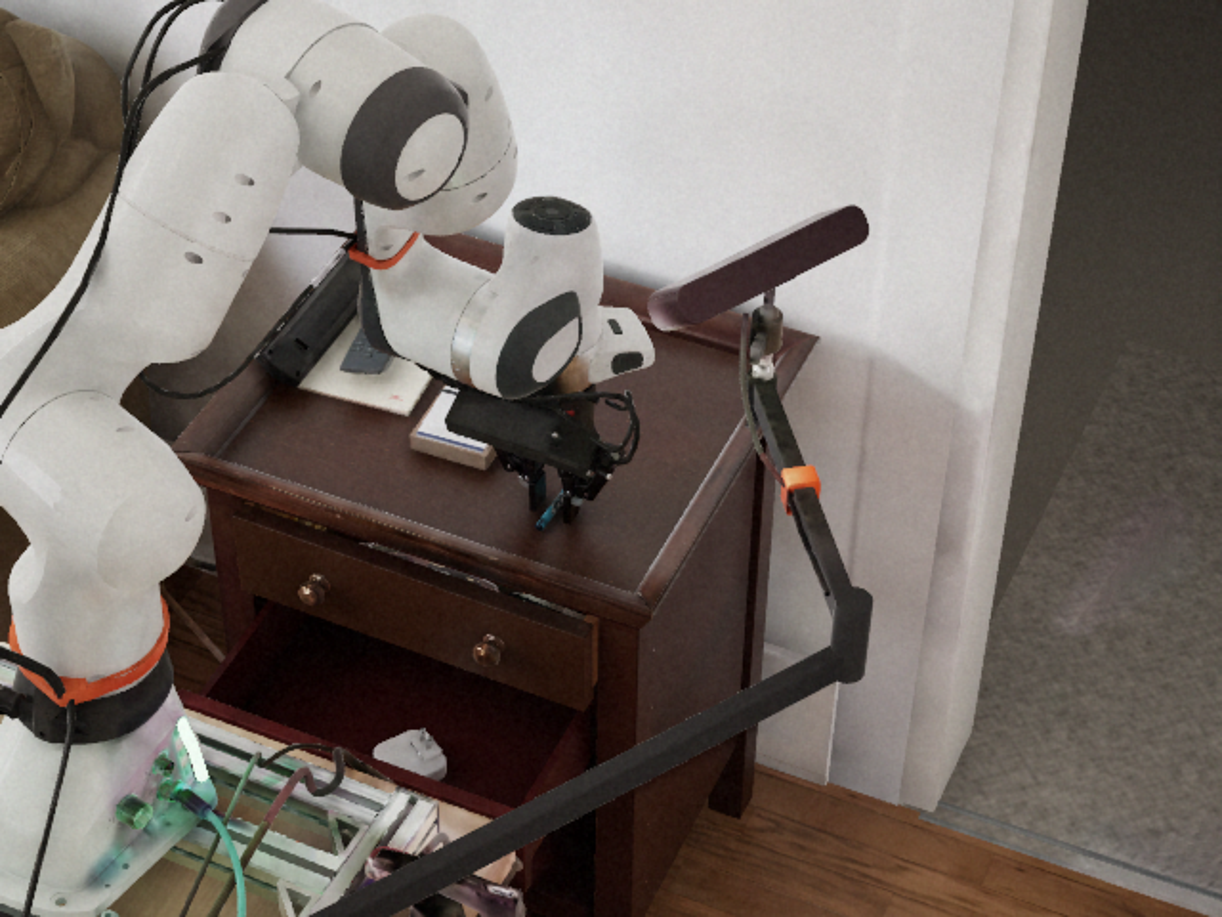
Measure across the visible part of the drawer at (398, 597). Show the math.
Physical span ≈ 38.2 cm
Edge pixels: (234, 539), (597, 667)
Span in pixels = √((597 - 234)² + (667 - 539)²) = 385 px
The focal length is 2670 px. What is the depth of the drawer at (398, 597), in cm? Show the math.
Depth = focal length · physical span / span in pixels = 2670 · 38.2 / 385 = 264.9 cm
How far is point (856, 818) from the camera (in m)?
3.115
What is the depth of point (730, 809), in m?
3.095
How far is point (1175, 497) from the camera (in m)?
3.516
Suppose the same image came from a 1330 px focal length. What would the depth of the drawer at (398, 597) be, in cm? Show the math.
Depth = focal length · physical span / span in pixels = 1330 · 38.2 / 385 = 132.0 cm
